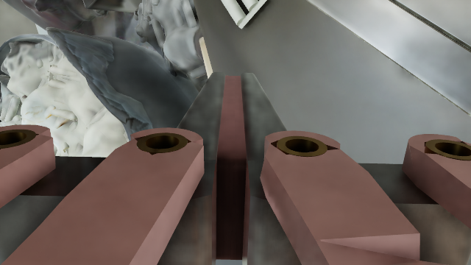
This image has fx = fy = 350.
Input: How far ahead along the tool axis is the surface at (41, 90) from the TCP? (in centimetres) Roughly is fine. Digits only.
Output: 21
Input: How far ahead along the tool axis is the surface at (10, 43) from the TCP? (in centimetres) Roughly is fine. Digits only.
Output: 26
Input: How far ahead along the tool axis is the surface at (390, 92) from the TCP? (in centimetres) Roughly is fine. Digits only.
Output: 8
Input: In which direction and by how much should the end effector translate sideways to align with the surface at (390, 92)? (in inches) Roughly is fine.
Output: right: 3
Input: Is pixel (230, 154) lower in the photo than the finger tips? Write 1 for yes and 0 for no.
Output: 1
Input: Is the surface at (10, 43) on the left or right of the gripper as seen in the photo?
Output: left
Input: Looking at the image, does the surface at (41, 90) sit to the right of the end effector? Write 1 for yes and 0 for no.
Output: 0
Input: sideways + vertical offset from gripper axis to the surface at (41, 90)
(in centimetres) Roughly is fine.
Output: left: 18 and down: 5
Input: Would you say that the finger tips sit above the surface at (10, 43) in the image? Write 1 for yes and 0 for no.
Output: 0
